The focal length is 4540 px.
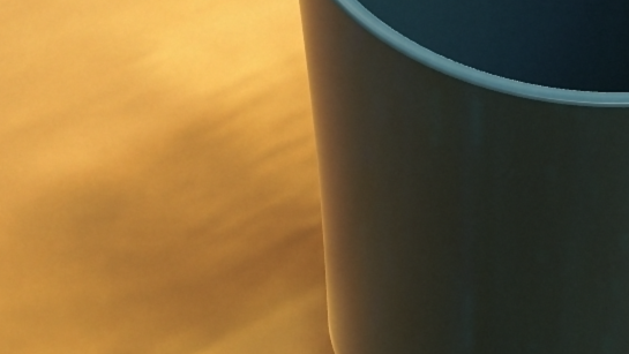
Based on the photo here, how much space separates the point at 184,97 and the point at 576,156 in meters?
0.128

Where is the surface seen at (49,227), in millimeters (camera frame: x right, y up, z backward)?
(-38, -7, -653)

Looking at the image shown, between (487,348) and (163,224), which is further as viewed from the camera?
(163,224)

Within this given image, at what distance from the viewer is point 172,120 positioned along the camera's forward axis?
0.671 m

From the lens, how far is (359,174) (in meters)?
0.583

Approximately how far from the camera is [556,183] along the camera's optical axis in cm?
56.2

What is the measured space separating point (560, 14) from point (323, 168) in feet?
0.172

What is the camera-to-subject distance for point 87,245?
25.62 inches

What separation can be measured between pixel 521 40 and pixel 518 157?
0.076 m

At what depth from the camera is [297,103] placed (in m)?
0.675

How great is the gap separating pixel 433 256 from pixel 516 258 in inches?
0.49

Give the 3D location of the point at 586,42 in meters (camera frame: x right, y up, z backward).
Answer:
(0.038, 0.019, -0.634)

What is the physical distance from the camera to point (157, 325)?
639 millimetres

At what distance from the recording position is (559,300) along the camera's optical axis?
58.0 cm

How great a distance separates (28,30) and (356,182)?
113 mm

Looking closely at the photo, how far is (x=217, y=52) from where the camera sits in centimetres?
68.2

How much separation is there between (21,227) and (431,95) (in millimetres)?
112

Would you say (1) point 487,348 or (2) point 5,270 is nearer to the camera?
(1) point 487,348

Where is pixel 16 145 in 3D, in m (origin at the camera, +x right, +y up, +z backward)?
(-0.044, 0.005, -0.666)

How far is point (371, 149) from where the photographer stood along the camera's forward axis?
0.576 meters
